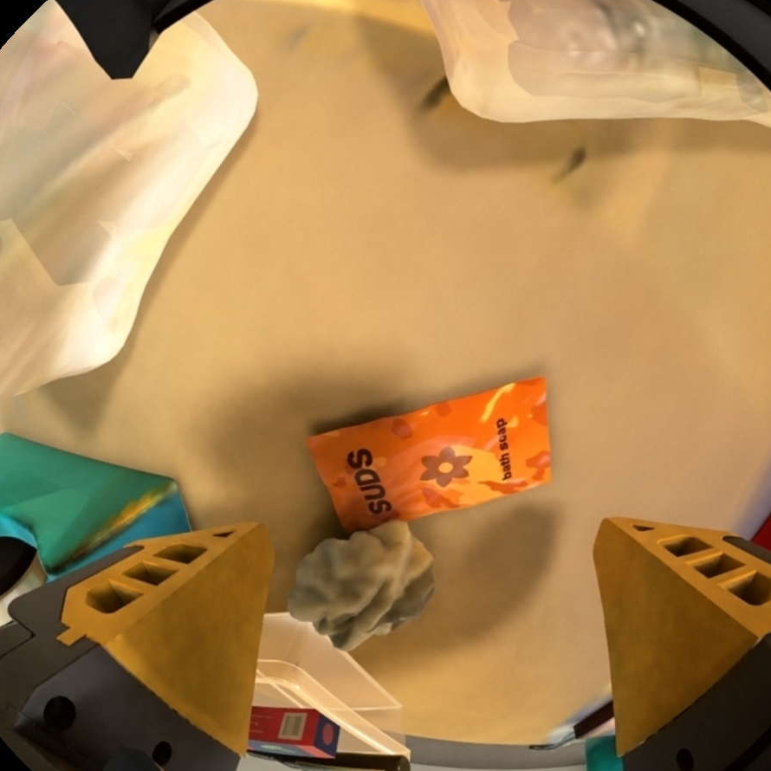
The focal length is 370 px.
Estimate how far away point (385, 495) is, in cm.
12.4
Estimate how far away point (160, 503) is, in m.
0.128
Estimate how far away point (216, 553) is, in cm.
6.7
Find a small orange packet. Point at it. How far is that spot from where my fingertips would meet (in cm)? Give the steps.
Where the fingertips would meet: at (434, 541), depth ≈ 9.0 cm
Small orange packet: at (391, 480), depth ≈ 12.2 cm
Ahead = object depth - fingertip depth = 12.2 - 9.0 = 3.2 cm
Right of the fingertips ≈ -1.2 cm
Down from the fingertips ≈ -0.9 cm
Straight-line distance = √(ahead² + right² + down²) = √(3.2² + (-1.2)² + (-0.9)²) = 3.5 cm
